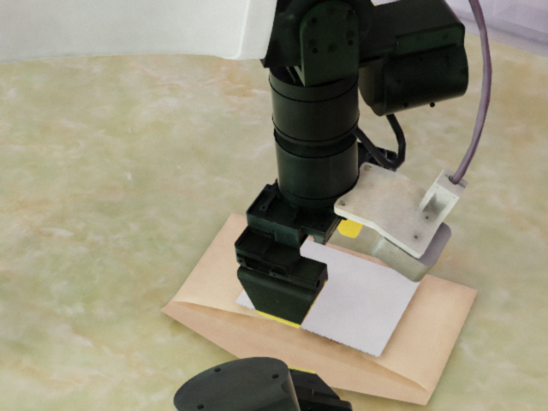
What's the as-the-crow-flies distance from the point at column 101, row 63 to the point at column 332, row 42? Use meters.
0.50
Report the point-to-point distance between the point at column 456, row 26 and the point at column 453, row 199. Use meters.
0.12
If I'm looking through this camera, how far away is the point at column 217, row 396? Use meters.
0.48
